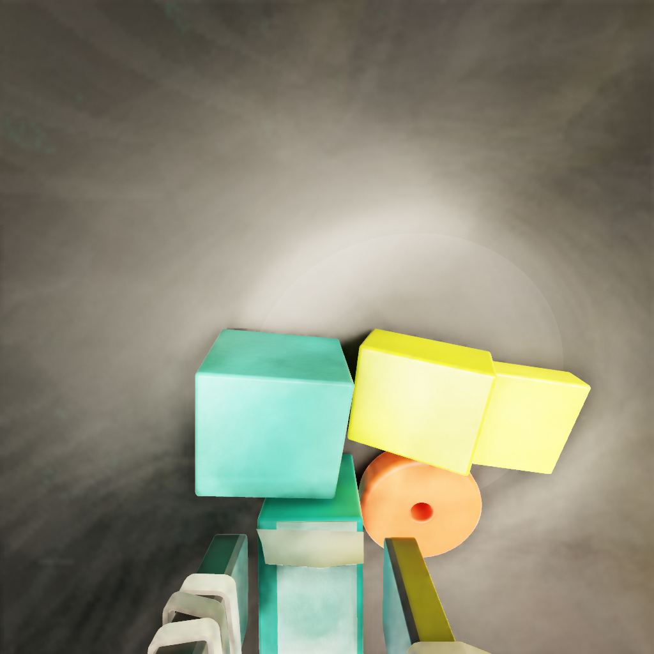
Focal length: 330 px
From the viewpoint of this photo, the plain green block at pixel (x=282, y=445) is 7 cm away.
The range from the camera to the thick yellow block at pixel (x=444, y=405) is 7 cm.
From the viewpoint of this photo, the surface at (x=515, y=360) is 9 cm away.
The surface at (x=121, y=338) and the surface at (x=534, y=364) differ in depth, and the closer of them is the surface at (x=121, y=338).
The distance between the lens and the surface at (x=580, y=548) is 10 cm.
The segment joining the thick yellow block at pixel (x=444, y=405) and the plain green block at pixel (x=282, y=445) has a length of 4 cm.
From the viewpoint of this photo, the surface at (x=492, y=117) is 6 cm away.
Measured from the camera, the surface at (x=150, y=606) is 8 cm away.
